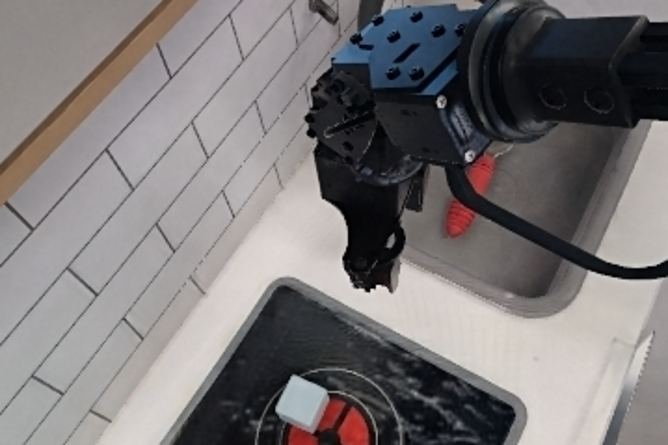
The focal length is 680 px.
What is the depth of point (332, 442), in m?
0.423
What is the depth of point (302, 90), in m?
0.486
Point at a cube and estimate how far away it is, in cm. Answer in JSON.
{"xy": [304, 397], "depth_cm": 41.4}
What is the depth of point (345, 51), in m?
0.275
